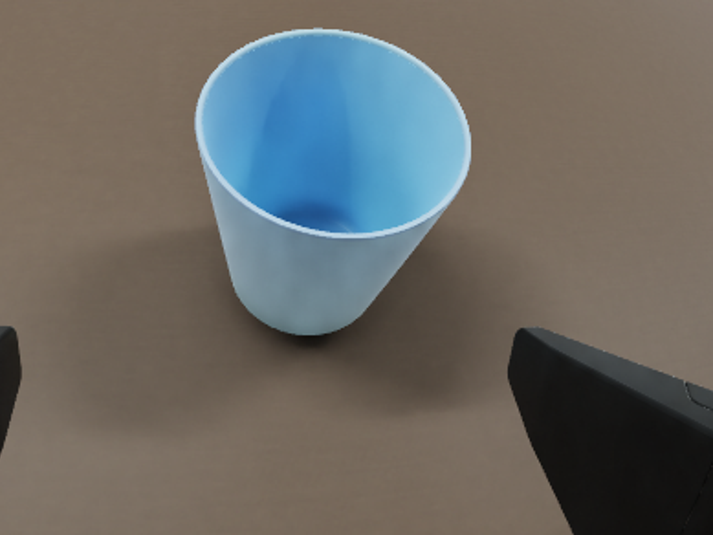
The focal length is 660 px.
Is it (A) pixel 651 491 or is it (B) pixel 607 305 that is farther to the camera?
(B) pixel 607 305

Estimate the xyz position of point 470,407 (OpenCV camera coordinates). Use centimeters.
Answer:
(4.1, 5.0, 22.9)

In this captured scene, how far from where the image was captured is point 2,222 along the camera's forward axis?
23.1cm

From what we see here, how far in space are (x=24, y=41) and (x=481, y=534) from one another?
0.300 m

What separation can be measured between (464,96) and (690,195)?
5.02 inches

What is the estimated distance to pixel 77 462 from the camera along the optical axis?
194 millimetres

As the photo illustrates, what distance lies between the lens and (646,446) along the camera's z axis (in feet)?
0.267

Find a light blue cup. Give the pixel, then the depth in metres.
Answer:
(294, 209), 0.251 metres

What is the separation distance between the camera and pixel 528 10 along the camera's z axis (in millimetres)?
356

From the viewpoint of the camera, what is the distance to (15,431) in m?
0.194

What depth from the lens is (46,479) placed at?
7.42 inches

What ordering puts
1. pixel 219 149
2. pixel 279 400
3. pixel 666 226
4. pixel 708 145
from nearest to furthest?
1. pixel 219 149
2. pixel 279 400
3. pixel 666 226
4. pixel 708 145

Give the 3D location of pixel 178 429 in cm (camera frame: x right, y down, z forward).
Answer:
(-5.7, 5.4, 20.6)

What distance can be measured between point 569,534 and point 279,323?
0.127 meters

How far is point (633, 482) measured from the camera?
83 mm

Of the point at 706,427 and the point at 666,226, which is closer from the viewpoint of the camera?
the point at 706,427

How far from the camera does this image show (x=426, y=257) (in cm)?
25.8

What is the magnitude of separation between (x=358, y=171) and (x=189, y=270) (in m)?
0.072
